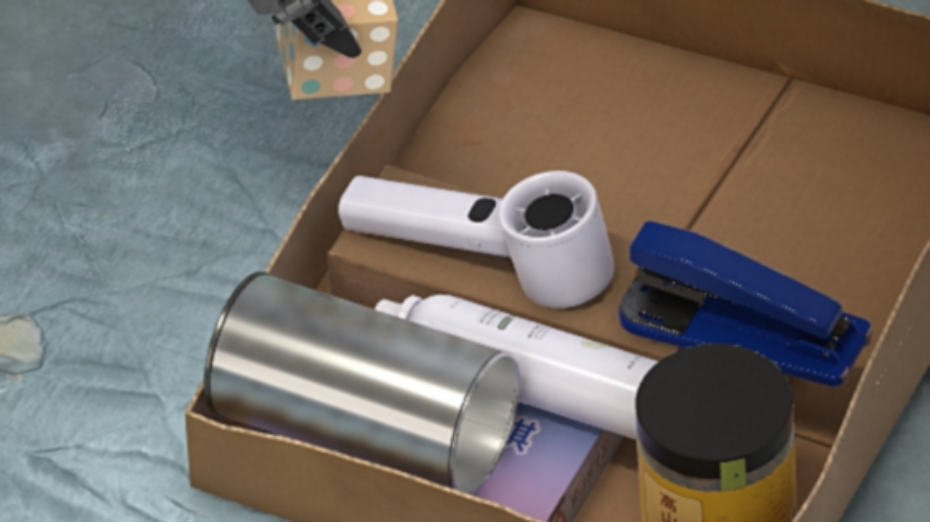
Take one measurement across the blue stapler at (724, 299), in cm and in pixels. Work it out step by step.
Real size ≈ 13.3 cm
Opposite edges: (636, 276), (871, 338)
Size in pixels = √((871 - 636)² + (338 - 276)²) = 243 px
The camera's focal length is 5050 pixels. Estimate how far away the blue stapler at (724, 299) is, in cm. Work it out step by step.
Depth = focal length · real size / size in pixels = 5050 · 13.3 / 243 = 276.4 cm
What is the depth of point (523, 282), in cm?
280.7
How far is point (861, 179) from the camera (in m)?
2.939
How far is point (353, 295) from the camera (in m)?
2.869
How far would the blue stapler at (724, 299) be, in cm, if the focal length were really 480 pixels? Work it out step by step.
Depth = focal length · real size / size in pixels = 480 · 13.3 / 243 = 26.3 cm
